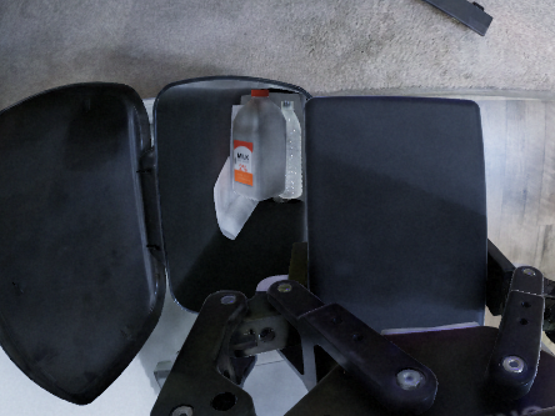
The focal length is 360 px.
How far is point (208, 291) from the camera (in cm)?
64.4
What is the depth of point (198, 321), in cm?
10.0
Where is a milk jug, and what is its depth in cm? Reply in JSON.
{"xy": [253, 183], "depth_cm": 77.1}
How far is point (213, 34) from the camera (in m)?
0.904
